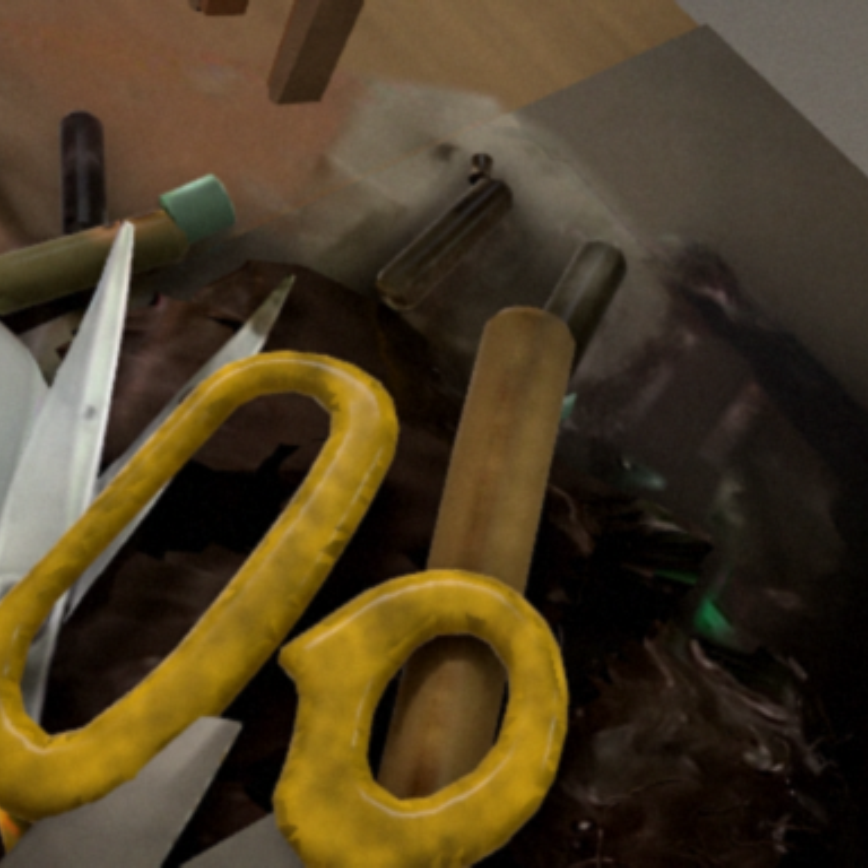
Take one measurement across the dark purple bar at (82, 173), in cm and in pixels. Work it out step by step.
Real size ≈ 1.2 cm
Opposite edges: (61, 174), (105, 172)
Size in the image = √((105 − 61)² + (174 − 172)²) = 44 px
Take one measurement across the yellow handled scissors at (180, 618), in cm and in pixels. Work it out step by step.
Real size ≈ 4.5 cm
Opposite edges: (52, 545), (262, 665)
Size in the image = √((262 − 52)² + (665 − 545)²) = 242 px
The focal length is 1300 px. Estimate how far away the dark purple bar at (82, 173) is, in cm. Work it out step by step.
Depth = focal length × real size / size in the image = 1300 × 1.2 / 44 = 35.5 cm
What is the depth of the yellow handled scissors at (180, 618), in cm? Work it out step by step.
Depth = focal length × real size / size in the image = 1300 × 4.5 / 242 = 24.2 cm
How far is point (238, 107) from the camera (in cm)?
39.3
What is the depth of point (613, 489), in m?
0.331
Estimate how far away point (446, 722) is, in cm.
23.9
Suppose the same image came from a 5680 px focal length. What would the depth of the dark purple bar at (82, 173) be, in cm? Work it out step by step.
Depth = focal length × real size / size in the image = 5680 × 1.2 / 44 = 154.9 cm
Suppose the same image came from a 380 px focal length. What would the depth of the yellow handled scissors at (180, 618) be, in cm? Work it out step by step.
Depth = focal length × real size / size in the image = 380 × 4.5 / 242 = 7.1 cm
